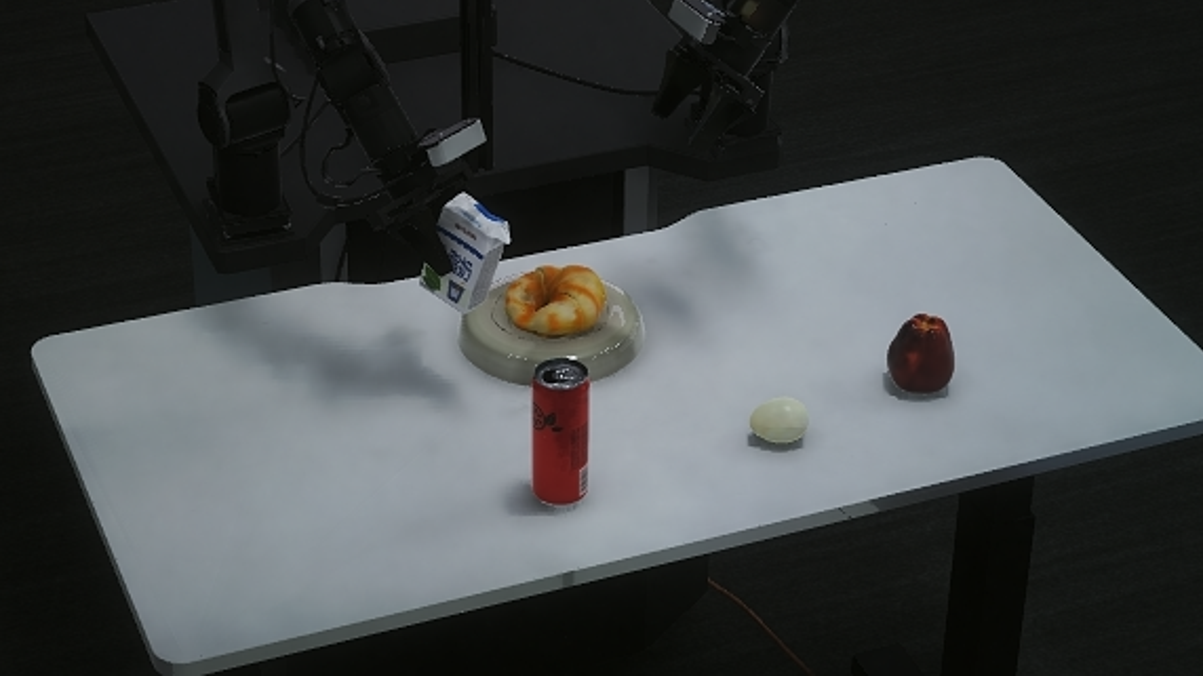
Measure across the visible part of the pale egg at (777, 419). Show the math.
Actual size ~ 6.1 cm
Opposite edges: (750, 419), (808, 419)
Size in the image = 808 - 750 = 58 px
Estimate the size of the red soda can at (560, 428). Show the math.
Actual size ~ 15.2 cm
Opposite edges: (560, 358), (560, 507)
Size in the image = 507 - 358 = 149 px
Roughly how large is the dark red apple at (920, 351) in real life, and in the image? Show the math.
Actual size ~ 8.6 cm
Opposite edges: (920, 313), (920, 393)
Size in the image = 393 - 313 = 80 px
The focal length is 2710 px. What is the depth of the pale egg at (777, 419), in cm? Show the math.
Distance from the camera = focal length * actual size / size in the image = 2710 * 6.1 / 58 = 285.0 cm
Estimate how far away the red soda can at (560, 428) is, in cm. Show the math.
Distance from the camera = focal length * actual size / size in the image = 2710 * 15.2 / 149 = 276.5 cm
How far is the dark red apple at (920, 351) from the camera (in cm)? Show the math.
Distance from the camera = focal length * actual size / size in the image = 2710 * 8.6 / 80 = 291.3 cm
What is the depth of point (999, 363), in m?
2.981
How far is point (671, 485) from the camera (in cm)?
277.2
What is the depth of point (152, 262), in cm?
453.3
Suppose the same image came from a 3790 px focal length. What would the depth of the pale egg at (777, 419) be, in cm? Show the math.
Distance from the camera = focal length * actual size / size in the image = 3790 * 6.1 / 58 = 398.6 cm
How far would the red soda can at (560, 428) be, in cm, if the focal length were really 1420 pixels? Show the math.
Distance from the camera = focal length * actual size / size in the image = 1420 * 15.2 / 149 = 144.9 cm
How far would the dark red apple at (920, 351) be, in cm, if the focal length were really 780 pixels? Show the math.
Distance from the camera = focal length * actual size / size in the image = 780 * 8.6 / 80 = 83.8 cm
